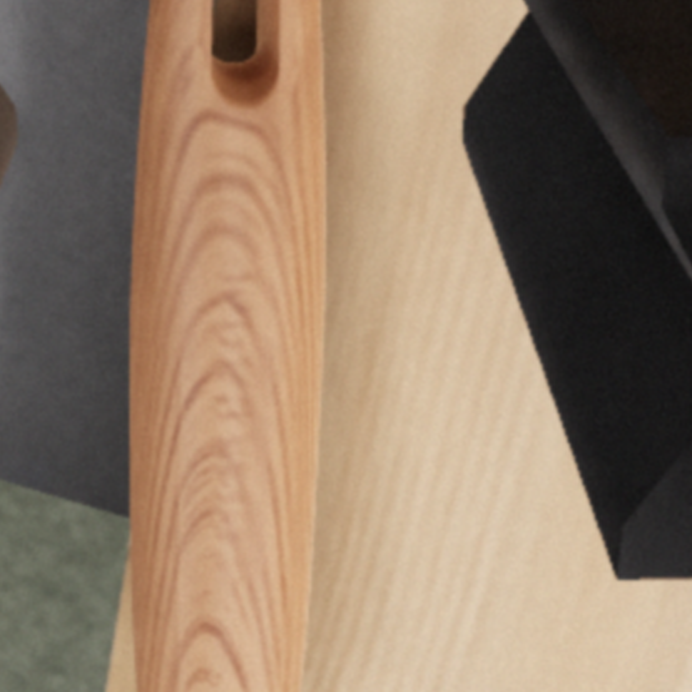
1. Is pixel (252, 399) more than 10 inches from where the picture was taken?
no
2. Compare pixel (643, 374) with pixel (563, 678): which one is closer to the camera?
pixel (643, 374)
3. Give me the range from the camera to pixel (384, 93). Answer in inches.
7.0 inches
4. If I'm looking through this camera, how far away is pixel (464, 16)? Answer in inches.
6.8 inches
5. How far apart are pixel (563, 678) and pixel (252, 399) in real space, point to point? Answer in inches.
2.8 inches
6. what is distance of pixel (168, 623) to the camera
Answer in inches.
7.2 inches
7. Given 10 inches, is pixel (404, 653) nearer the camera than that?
yes
